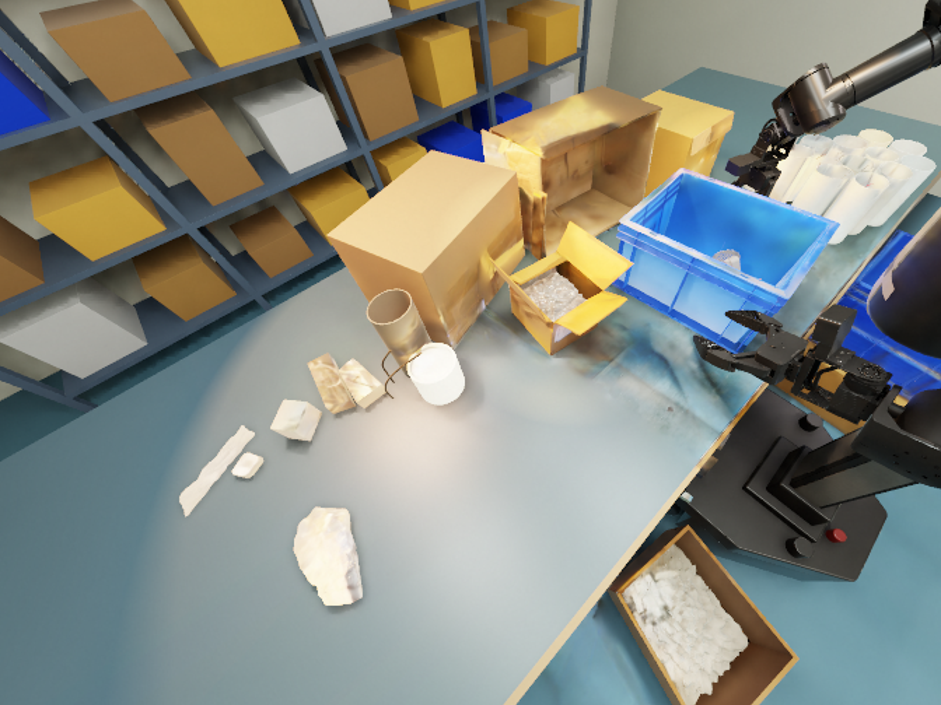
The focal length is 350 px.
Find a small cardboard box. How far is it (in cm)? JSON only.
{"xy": [581, 266], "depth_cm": 87.4}
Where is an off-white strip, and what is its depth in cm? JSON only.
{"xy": [193, 490], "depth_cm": 75.1}
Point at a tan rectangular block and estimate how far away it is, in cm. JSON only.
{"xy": [333, 379], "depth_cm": 86.3}
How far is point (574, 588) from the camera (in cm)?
62.9
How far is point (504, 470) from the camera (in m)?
0.753
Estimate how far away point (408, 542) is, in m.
0.687
